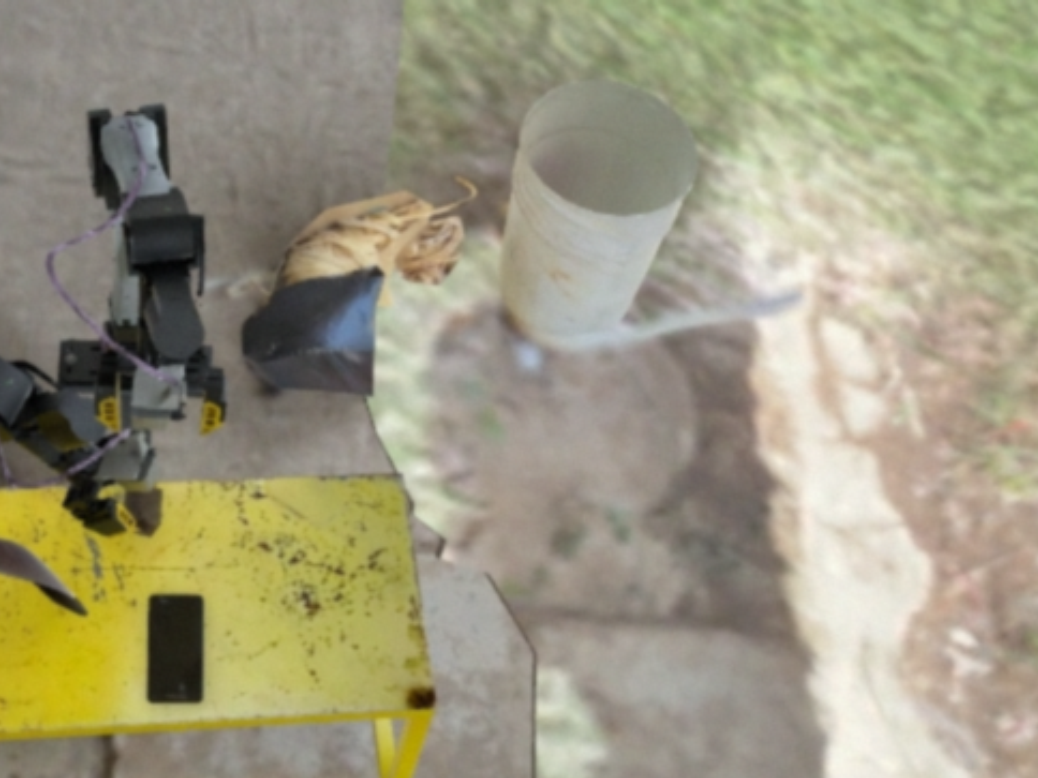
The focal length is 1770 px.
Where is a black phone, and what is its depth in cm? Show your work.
Pixel: (176, 629)
Endpoints: (147, 648), (203, 648)
Apparent span = 203 − 147 = 56 px
True span ≈ 6.9 cm
Distance from the camera = focal length × true span / apparent span = 1770 × 6.9 / 56 = 218.1 cm
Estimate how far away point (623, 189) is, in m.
3.50
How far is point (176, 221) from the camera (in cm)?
191.1
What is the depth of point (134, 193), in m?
1.93
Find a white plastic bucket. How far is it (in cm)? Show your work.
Pixel: (620, 151)
Endpoints: (574, 333), (621, 81)
Apparent span = √((621 − 574)² + (333 − 81)²) = 256 px
True span ≈ 48.6 cm
Distance from the camera = focal length × true span / apparent span = 1770 × 48.6 / 256 = 336.0 cm
